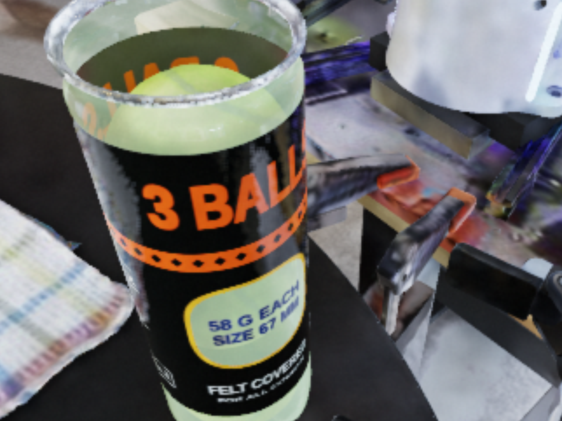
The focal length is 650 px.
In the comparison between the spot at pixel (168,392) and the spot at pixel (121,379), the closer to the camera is the spot at pixel (168,392).
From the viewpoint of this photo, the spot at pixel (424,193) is 0.493 m away.
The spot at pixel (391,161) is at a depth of 0.487 m.
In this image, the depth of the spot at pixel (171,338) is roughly 0.261 m.
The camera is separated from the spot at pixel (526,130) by 0.487 m.
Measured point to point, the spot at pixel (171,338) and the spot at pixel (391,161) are 0.273 m apart.
